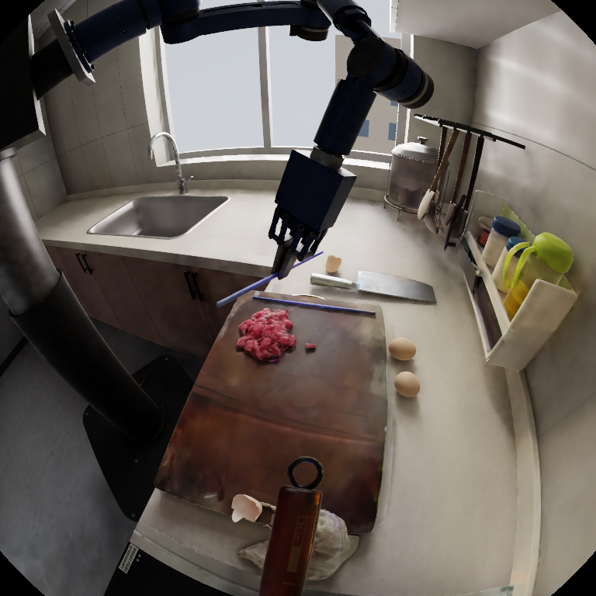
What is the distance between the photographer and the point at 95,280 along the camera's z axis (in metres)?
1.20

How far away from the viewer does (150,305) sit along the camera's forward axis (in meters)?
1.14

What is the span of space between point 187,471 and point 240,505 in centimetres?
9.3

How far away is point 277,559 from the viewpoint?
12.0cm

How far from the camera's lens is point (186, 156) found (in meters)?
1.36

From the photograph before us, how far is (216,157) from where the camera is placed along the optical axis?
4.205ft

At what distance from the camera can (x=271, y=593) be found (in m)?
0.10

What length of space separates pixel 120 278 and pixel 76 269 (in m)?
0.48

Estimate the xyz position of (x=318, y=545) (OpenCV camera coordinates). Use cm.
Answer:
(2.4, 29.0, 22.2)

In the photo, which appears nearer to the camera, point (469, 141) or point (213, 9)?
point (213, 9)

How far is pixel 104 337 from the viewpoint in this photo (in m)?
1.55

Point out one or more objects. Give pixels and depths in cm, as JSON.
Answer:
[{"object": "brown cabinet door", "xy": [134, 320], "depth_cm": 130.4}, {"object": "white wall shelf", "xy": [546, 298], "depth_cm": 29.0}, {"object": "utensil rack", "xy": [491, 136], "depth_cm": 43.3}]

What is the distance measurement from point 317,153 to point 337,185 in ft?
0.15

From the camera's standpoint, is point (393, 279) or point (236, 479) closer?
point (236, 479)

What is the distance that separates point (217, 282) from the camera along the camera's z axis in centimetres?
89.3

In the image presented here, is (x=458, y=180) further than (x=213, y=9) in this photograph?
Yes

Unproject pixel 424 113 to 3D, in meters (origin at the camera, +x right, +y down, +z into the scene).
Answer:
(0.500, -0.730, 0.811)

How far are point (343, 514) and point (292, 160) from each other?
0.46m
